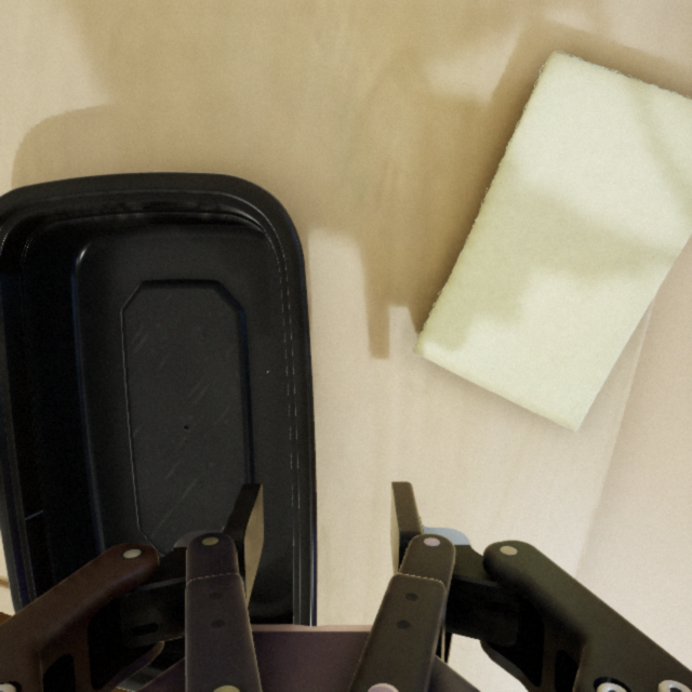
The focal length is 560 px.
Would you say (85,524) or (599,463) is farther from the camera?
(85,524)

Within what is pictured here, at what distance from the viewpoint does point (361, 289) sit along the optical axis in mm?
238

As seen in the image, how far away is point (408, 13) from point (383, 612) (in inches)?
8.33

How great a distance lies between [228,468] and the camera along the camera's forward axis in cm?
26.4

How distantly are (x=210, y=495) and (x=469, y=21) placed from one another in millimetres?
233

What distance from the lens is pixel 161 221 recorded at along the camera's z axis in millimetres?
243

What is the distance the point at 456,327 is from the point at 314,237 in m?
0.075

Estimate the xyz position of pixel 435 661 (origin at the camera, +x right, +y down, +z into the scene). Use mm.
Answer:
(17, 59, 104)

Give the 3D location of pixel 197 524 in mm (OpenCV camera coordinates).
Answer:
(-73, 88, 274)

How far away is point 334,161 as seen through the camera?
0.233 metres

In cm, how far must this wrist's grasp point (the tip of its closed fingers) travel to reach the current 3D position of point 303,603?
5.6

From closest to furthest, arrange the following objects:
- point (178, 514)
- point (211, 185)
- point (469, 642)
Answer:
point (211, 185), point (469, 642), point (178, 514)

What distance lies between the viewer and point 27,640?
10.5cm

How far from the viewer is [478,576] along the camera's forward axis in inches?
5.32

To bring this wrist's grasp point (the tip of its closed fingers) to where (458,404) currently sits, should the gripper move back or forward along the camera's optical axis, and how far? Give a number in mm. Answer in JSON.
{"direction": "forward", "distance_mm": 46}

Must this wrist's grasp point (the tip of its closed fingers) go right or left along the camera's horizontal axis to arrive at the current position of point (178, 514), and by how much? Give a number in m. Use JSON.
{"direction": "left", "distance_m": 0.076}

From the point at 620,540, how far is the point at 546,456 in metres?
0.075

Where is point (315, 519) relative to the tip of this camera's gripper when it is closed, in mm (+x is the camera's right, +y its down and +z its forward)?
(-6, 11, 24)

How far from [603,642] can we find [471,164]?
17.1 centimetres

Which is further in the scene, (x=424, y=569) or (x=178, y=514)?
(x=178, y=514)

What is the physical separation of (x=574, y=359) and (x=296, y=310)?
0.331ft

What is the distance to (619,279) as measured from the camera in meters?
0.191

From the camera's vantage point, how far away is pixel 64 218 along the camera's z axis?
236mm

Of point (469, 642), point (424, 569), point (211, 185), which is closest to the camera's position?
point (424, 569)

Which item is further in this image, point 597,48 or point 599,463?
point 599,463

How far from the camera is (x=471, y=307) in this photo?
0.672 ft

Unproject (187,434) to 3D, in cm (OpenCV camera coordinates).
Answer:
(-7.6, 4.2, 26.7)
